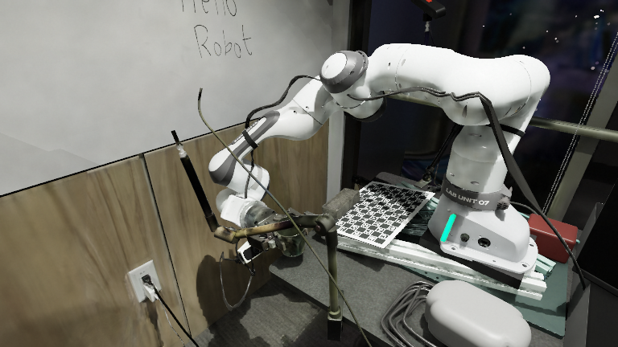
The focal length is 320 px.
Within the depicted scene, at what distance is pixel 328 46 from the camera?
145.9 centimetres

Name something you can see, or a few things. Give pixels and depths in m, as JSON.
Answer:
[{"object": "white charger", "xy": [146, 287], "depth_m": 1.098}, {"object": "rectangular block", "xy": [352, 196], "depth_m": 0.871}, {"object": "checkered calibration board", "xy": [372, 216], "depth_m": 0.816}, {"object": "cable coil", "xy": [410, 308], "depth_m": 0.632}]

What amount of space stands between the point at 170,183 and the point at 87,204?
0.242m

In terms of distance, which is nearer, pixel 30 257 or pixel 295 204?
pixel 30 257

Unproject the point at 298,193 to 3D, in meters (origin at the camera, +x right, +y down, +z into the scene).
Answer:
(-0.052, 0.102, 1.646)

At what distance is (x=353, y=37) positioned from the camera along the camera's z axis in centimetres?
163.5

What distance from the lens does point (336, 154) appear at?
5.913 ft

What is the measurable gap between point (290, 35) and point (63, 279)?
1.119 m

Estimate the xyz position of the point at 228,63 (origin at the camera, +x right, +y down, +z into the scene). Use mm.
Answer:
(-276, -381, 1099)

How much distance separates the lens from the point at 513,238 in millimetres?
629

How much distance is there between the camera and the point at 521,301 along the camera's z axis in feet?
2.107

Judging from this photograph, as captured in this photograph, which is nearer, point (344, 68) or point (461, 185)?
point (461, 185)

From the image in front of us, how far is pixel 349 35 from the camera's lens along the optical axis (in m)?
1.606

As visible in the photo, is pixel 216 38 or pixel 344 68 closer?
pixel 344 68

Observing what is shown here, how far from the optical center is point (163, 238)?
3.747ft

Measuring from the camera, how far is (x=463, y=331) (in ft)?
1.678

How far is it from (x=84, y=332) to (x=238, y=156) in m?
0.789

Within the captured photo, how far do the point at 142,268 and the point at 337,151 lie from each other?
43.75 inches
